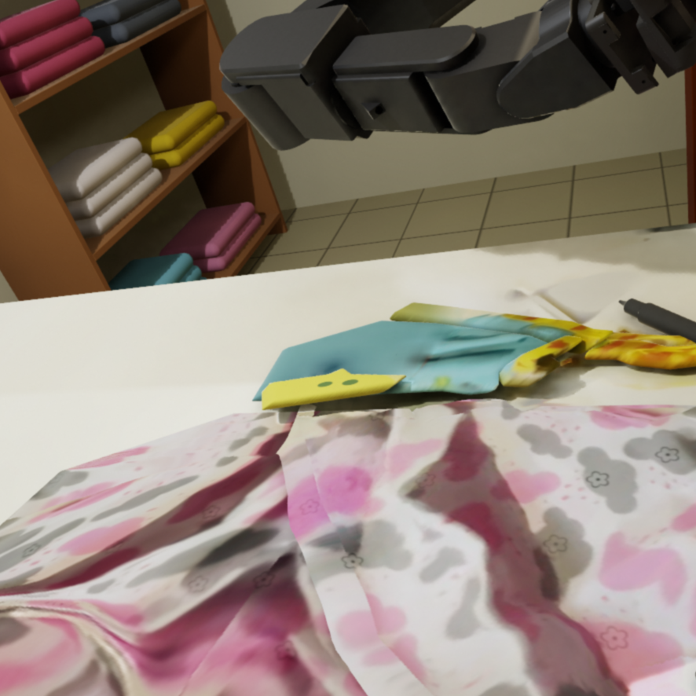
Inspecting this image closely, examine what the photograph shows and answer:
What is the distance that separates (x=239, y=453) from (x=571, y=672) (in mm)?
344

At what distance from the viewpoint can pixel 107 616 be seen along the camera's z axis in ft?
1.63

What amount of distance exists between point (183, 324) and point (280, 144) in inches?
9.94

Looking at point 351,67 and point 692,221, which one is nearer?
point 351,67

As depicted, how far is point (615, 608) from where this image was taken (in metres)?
0.41

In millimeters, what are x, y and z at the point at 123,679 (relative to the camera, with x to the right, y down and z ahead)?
(-143, 212, 452)

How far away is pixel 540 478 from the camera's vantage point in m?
0.51

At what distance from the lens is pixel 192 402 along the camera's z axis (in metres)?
0.72

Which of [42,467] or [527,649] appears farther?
[42,467]

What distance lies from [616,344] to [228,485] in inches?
13.47

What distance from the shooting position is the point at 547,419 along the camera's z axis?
556mm

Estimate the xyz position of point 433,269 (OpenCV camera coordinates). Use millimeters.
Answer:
(97, -90, 811)

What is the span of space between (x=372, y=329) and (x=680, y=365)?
27.8cm

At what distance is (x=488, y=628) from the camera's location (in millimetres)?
414

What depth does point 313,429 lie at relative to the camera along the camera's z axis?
0.61 metres

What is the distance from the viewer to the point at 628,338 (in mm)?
596

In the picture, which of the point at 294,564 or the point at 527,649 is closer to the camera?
the point at 527,649

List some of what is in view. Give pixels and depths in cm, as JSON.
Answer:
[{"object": "black marker pen", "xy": [672, 320], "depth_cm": 58.9}]
